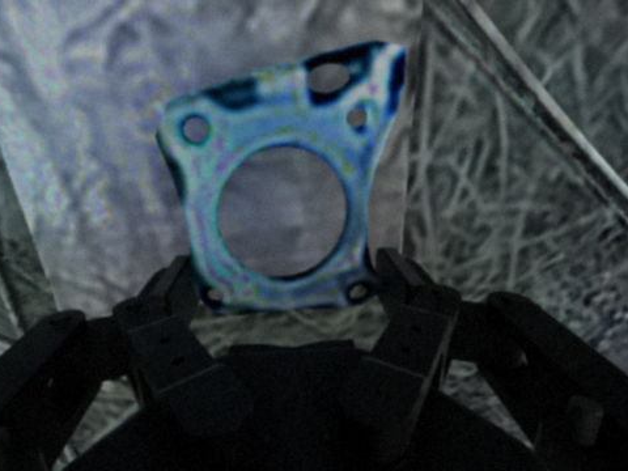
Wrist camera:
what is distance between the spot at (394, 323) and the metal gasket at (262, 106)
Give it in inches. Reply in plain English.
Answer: 3.2 inches or so.
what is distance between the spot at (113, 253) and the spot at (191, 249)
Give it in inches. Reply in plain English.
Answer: 2.8 inches or so.
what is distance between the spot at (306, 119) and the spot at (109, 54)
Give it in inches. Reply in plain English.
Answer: 3.7 inches or so.
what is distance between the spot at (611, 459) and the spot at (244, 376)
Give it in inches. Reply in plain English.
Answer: 2.8 inches or so.
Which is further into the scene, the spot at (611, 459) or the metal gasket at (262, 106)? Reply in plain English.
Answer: The metal gasket at (262, 106) is the more distant one.
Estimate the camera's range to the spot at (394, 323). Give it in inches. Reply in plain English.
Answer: Roughly 3.3 inches.
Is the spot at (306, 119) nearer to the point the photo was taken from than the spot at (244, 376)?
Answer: No.
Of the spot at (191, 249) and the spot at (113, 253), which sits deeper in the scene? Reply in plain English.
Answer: My answer is the spot at (113, 253).
